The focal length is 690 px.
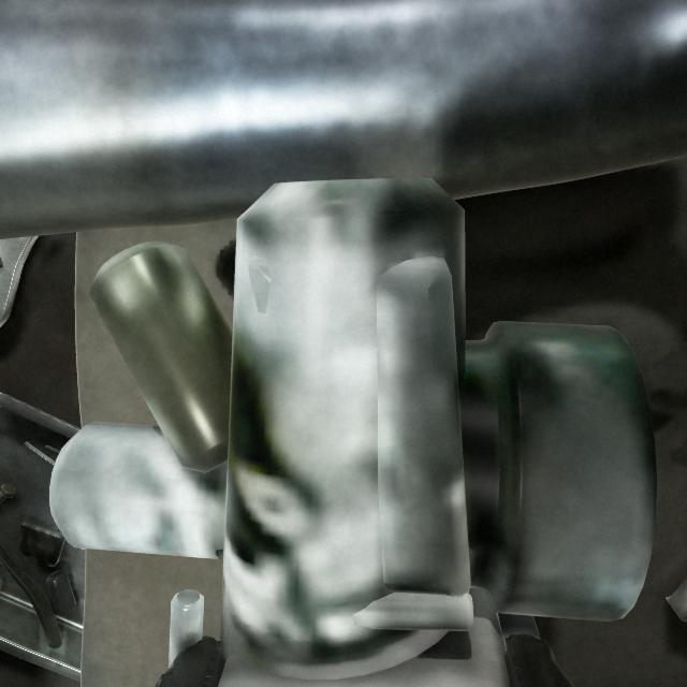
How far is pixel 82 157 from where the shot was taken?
0.114 m

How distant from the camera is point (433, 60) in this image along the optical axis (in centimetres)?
10.7

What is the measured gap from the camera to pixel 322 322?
78 millimetres

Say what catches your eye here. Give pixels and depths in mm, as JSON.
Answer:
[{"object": "carburetor", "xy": [463, 476], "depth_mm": 86}]

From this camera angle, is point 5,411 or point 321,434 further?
point 5,411

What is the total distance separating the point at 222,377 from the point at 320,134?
0.143 ft

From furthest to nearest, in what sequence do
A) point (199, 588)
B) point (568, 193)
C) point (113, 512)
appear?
point (199, 588) → point (568, 193) → point (113, 512)

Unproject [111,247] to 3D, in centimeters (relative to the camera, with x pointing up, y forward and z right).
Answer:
(2.0, 14.5, -4.9)

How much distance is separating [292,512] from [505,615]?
0.152 feet

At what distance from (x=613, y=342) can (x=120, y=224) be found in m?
0.087

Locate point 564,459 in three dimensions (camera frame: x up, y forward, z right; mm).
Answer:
(-14, 85, 27)

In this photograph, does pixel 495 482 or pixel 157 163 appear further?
pixel 157 163

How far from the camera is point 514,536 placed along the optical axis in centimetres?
8.6

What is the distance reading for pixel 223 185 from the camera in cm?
11.7

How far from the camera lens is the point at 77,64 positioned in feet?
0.363

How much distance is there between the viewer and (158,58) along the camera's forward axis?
0.361ft

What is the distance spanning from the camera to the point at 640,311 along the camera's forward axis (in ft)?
0.451

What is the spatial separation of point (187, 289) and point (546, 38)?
67 millimetres
